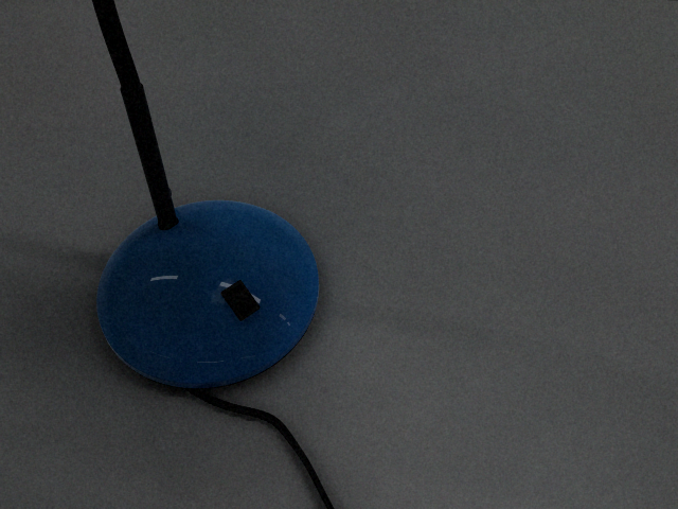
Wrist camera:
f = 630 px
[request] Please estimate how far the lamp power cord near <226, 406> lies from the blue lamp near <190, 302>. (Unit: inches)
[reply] Roughly 2.5 inches
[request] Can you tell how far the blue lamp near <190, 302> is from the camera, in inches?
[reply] Roughly 14.5 inches
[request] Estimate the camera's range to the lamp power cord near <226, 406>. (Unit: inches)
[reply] Roughly 14.4 inches
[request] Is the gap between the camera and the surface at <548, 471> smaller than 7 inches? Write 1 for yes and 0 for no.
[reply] 0
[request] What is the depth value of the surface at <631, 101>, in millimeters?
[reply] Roughly 523 millimeters
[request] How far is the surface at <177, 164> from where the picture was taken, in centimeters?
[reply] Roughly 48.6 centimeters
